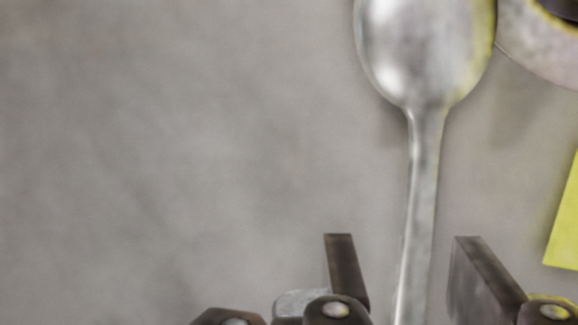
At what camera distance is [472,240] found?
0.163 meters

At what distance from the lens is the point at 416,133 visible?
0.625 feet

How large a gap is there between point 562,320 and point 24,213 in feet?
0.481

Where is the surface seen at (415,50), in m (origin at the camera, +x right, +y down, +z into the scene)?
(0.034, -0.030, 0.179)

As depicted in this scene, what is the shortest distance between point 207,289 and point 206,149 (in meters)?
0.044

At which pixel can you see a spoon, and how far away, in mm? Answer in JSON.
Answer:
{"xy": [442, 36], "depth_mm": 178}

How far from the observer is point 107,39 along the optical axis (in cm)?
18.4

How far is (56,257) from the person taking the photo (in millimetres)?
200

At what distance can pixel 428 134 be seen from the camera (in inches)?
7.51

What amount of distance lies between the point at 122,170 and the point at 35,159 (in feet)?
0.080

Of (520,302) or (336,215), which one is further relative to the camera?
(336,215)

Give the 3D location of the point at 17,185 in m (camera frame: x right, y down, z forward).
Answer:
(-0.078, 0.007, 0.193)

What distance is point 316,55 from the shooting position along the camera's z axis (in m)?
0.189

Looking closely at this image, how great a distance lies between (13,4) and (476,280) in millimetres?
137

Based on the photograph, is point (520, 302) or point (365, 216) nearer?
point (520, 302)

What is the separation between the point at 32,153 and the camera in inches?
7.53

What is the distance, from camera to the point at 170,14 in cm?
18.4
